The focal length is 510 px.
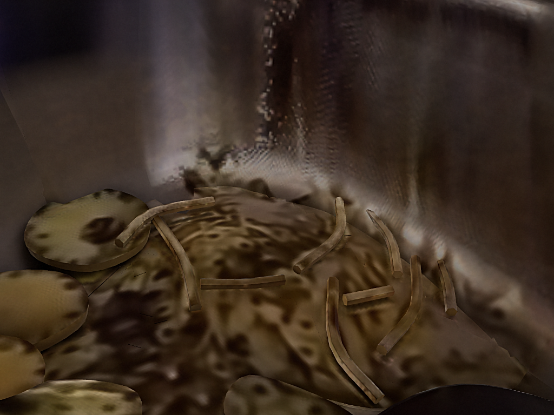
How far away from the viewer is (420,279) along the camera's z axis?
0.283 metres

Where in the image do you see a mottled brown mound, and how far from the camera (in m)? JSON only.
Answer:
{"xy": [252, 233], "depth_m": 0.295}

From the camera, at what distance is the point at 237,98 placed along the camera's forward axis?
0.333 meters

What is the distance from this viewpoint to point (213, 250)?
276 millimetres

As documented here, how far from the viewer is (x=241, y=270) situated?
10.50 inches

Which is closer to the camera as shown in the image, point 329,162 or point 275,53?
point 275,53

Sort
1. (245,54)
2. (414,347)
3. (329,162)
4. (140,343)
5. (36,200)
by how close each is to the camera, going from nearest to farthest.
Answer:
(140,343), (414,347), (36,200), (245,54), (329,162)

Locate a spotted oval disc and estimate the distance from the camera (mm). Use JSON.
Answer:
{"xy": [80, 247], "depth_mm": 268}

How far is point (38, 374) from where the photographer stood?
0.613 ft

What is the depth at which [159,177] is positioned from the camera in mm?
329

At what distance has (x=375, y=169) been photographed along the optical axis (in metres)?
0.323

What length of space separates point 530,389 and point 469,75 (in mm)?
158

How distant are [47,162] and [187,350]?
5.32 inches

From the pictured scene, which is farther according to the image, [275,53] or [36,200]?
[275,53]

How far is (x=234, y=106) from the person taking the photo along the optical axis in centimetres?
33.6

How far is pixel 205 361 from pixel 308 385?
0.046 meters

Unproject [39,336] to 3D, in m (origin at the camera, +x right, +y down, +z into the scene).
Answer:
(-0.099, 0.054, 0.213)

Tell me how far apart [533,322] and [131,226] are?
21.9 centimetres

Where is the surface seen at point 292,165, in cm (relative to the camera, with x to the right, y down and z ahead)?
(1.1, -2.9, 35.1)
